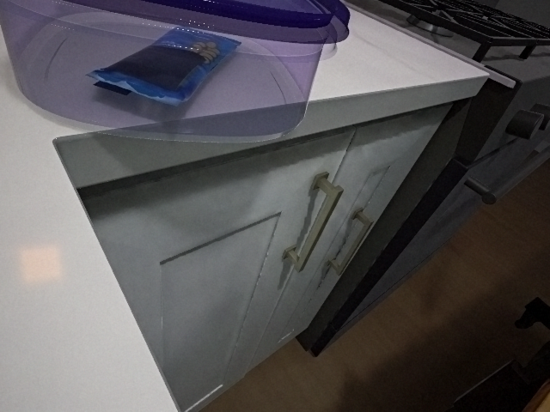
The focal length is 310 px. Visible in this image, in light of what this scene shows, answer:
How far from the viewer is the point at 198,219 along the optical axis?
0.255m

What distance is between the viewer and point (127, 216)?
0.206 metres

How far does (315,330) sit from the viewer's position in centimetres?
94.8

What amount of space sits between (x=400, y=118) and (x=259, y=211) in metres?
0.211

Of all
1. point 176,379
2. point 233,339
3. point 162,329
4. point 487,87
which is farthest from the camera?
point 233,339

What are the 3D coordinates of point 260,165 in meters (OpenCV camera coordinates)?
(-0.012, -0.034, 0.261)

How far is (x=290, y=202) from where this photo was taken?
337 mm

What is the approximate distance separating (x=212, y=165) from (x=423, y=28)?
1.790ft

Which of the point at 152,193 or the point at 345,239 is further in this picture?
the point at 345,239

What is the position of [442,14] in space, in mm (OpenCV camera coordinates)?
(285, -328, 534)

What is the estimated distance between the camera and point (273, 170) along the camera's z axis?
27.8cm

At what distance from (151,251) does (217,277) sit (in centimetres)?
12.3

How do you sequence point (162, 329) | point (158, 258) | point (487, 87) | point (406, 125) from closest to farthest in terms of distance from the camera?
point (158, 258) < point (162, 329) < point (406, 125) < point (487, 87)

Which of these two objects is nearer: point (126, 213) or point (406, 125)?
point (126, 213)

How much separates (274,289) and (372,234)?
11.06 inches

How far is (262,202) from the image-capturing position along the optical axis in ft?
0.992

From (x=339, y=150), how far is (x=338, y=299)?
59.0 cm

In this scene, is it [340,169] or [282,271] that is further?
[282,271]

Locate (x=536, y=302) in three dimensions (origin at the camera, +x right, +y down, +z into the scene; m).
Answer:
(1.026, 0.379, 1.227)

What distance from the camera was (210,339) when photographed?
0.473 meters

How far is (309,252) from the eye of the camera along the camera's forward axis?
39.0 cm

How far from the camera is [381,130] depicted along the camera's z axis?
1.202 ft

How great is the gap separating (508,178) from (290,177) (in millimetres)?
492
